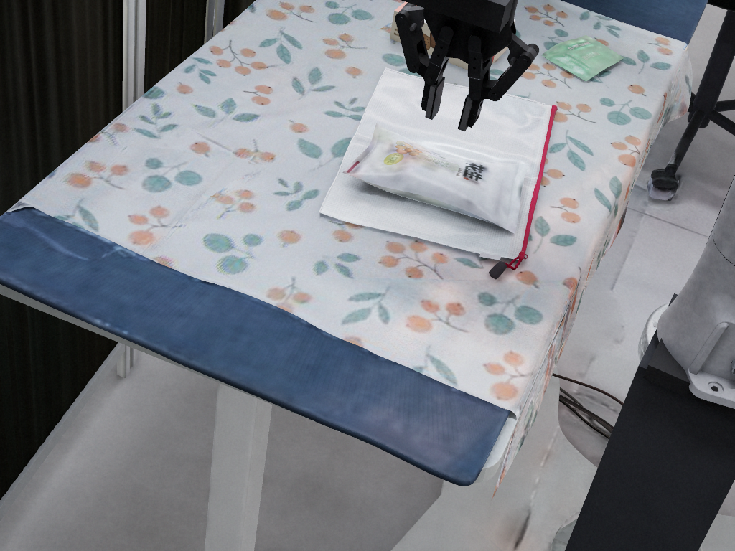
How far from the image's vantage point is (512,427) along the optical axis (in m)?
1.24

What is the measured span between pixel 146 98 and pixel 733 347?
0.78 metres

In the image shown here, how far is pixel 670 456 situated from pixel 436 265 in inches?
13.19

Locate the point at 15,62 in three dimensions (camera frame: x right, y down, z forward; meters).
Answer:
(-0.427, -0.258, 1.497)

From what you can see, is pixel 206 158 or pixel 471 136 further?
pixel 471 136

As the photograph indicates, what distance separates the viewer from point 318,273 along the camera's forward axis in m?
1.36

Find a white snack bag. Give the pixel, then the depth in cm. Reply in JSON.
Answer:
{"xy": [501, 181], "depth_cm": 148.2}

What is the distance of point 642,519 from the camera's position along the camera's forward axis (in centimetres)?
144.1

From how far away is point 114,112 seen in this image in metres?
1.81

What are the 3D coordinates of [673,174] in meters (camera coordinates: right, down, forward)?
(0.699, -0.230, 2.817)

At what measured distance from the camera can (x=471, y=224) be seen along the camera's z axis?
145.5 centimetres

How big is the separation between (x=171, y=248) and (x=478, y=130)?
18.26 inches

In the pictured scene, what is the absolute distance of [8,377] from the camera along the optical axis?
1.75 meters

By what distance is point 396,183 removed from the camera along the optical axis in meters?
1.45

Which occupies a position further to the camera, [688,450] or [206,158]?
[206,158]

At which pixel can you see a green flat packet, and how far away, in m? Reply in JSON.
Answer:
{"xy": [588, 62], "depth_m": 1.764}

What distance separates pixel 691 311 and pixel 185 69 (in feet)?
2.42

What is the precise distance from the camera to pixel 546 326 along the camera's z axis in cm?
134.2

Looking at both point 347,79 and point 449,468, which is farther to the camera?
point 347,79
